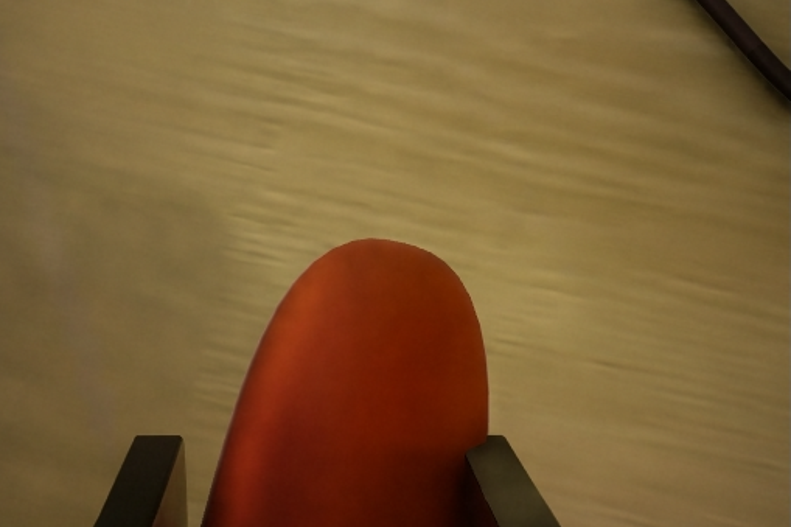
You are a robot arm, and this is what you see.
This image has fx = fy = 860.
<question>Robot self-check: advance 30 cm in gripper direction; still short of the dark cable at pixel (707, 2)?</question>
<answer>no</answer>
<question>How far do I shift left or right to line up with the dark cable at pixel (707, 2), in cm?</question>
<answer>right 11.4</answer>
